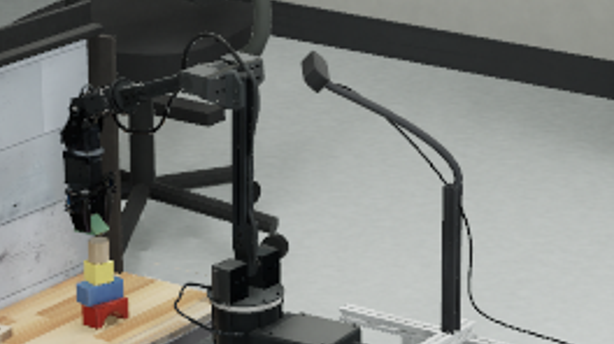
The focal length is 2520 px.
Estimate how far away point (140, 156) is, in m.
5.30
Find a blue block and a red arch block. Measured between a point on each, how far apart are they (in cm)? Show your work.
Blue block: at (84, 296), depth ≈ 344.5 cm
Red arch block: at (119, 307), depth ≈ 347.5 cm
Gap in the image plane ≈ 4.6 cm
Depth gap = 347.5 - 344.5 = 3.0 cm
Total distance = √(gap in the image plane² + depth gap²) = √(4.6² + 3.0²) = 5.5 cm
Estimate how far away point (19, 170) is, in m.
3.49
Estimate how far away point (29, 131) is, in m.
3.49
